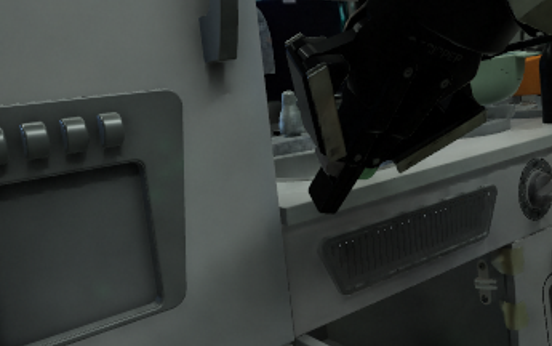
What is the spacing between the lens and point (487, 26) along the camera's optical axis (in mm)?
248

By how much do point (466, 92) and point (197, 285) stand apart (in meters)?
0.19

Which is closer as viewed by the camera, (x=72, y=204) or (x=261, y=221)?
(x=72, y=204)

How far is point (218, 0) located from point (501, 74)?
39.1cm

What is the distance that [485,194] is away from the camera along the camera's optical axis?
0.48 m

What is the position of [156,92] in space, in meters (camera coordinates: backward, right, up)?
(-0.320, -0.065, 0.044)

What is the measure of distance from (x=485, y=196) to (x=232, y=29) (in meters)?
0.28

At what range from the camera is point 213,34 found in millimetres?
322

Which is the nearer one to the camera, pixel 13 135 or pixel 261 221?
pixel 13 135

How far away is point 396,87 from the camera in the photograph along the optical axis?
0.920 feet

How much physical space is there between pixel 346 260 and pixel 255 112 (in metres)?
0.12

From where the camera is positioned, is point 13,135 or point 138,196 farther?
point 138,196

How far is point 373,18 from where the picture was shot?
263mm

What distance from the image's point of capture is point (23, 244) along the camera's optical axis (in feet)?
0.97

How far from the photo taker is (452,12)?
24.4 centimetres

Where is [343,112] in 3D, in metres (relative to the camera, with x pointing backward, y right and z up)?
(-0.314, 0.037, 0.033)

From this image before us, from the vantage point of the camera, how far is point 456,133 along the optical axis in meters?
0.32
